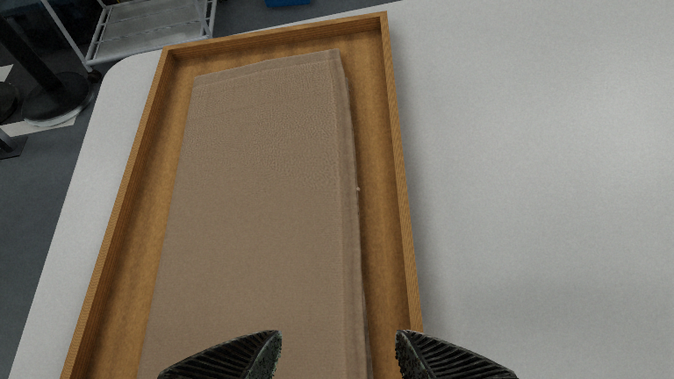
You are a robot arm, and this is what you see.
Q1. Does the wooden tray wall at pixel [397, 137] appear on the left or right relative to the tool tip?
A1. right

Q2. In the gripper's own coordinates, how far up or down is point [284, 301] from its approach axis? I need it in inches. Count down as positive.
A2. 1.8

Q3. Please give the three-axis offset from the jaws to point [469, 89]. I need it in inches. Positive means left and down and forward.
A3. [-5.0, -4.4, 11.3]

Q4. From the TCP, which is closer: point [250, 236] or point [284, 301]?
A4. point [284, 301]

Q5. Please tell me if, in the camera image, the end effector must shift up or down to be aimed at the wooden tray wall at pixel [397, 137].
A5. up

